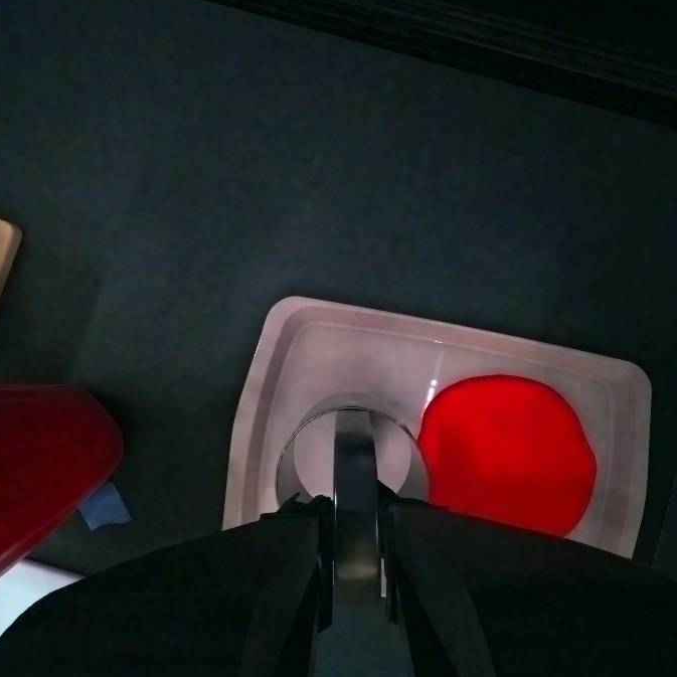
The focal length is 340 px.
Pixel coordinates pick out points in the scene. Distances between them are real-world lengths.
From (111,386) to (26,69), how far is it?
0.199m

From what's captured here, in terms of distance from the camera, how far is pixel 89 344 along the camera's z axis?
0.668ft

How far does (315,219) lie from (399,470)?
15.3 centimetres

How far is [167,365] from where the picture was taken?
0.663ft

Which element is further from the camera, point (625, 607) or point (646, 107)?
point (646, 107)

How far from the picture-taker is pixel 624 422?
18.9cm

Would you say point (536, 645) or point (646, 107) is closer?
point (536, 645)

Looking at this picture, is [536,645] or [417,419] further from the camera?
[417,419]

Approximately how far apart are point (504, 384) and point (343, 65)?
210 millimetres

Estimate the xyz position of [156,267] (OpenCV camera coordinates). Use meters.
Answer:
(-0.107, -0.043, 0.203)

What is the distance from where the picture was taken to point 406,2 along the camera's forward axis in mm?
181

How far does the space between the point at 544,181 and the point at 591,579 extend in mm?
226

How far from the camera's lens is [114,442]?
7.38 inches

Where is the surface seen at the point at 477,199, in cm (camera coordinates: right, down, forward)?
(8.3, -8.3, 19.8)

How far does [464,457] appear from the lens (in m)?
0.187

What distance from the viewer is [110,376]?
0.203m

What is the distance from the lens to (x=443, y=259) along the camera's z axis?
0.198 m

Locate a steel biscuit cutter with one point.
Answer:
(352, 409)
